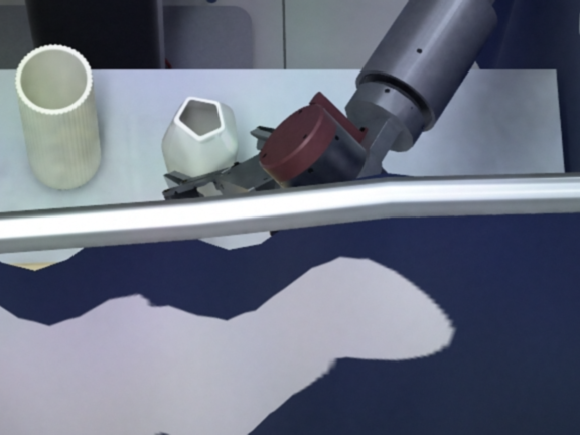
1. What's the z-distance of pixel (92, 170) from the camera?
A) 205 centimeters
B) 407 centimeters
A) 205 centimeters
2. What's the z-distance of the white cylindrical vase near (55, 138) from the camera?
A) 488 centimeters
B) 777 centimeters
C) 307 centimeters
D) 193 centimeters
D) 193 centimeters
3. What's the z-distance of pixel (545, 83) from the camera?
A) 132 centimeters
B) 213 centimeters
B) 213 centimeters
4. What's the z-distance of pixel (9, 64) from the camera?
A) 926 centimeters
B) 516 centimeters
C) 1661 centimeters
D) 288 centimeters
D) 288 centimeters
5. What's the z-distance of pixel (370, 99) from the camera?
A) 325 centimeters
B) 148 centimeters
B) 148 centimeters
